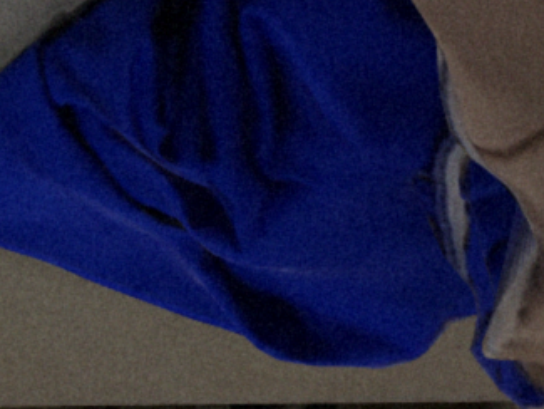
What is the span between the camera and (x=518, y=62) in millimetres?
245

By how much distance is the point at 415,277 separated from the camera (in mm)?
436

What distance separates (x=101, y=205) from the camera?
442 mm

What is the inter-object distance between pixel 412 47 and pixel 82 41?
4.03 inches

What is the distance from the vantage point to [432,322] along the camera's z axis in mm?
454

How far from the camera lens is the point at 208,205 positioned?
1.342 ft

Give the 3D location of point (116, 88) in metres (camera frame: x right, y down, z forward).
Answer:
(-0.037, -0.027, 0.391)

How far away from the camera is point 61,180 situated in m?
0.434

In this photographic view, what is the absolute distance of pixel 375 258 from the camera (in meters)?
0.416

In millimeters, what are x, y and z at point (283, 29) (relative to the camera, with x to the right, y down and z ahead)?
(3, -37, 357)

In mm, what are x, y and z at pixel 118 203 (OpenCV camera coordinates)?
(-40, 0, 433)

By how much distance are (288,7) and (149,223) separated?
0.350ft

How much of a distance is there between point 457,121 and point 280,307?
190mm

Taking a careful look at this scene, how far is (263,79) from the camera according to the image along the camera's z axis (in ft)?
1.227

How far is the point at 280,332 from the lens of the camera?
46.2cm
